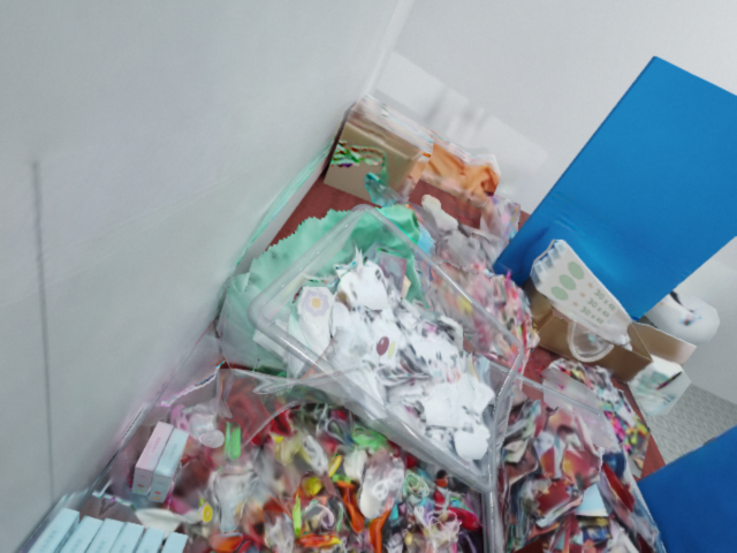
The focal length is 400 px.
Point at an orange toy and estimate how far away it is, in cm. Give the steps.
Location: (226, 546)
Edges: (211, 542), (241, 542)
Size in the image = 241 - 211 = 30 px
Physical size ~ 3.9 cm
Distance = focal length * physical size / size in the image = 400 * 3.9 / 30 = 52.0 cm
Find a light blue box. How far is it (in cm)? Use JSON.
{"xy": [174, 545], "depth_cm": 45.1}
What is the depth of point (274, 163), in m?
0.707
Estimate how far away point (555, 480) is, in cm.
67.2
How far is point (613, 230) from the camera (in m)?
1.318
